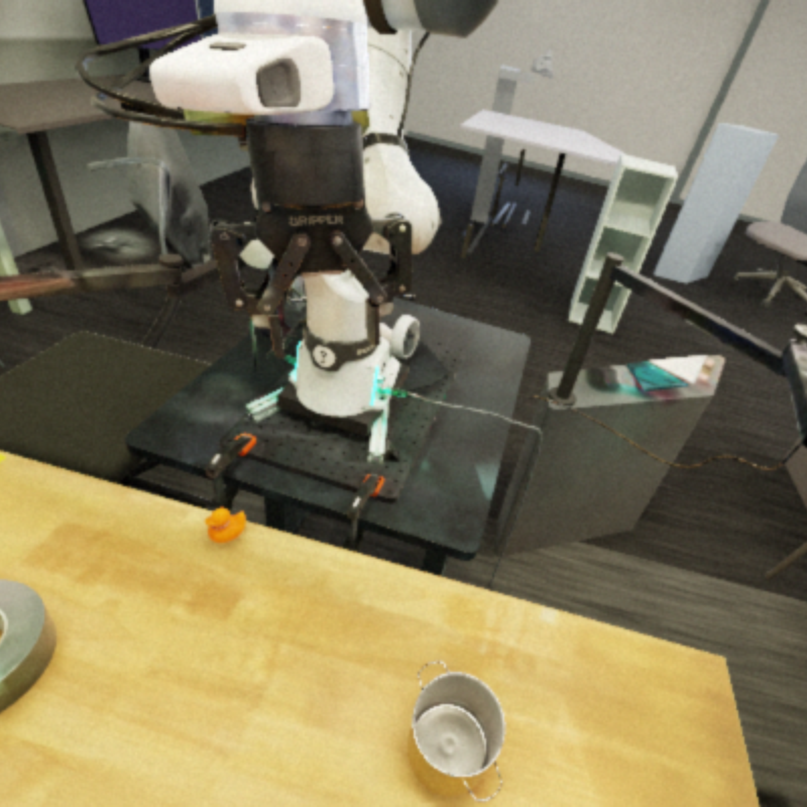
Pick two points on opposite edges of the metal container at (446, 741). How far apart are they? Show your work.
True size ≈ 10.0 cm
Edge pixels: (409, 729), (504, 733)
Size in pixels = √((504 − 409)² + (733 − 729)²) = 95 px
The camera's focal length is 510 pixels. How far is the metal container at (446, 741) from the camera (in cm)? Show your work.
Distance = focal length × true size / size in pixels = 510 × 10.0 / 95 = 53.7 cm
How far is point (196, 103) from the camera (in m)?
0.263
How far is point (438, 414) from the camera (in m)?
1.015
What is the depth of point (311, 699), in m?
0.565
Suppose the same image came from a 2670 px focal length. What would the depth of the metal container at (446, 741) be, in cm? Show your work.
Distance = focal length × true size / size in pixels = 2670 × 10.0 / 95 = 281.1 cm
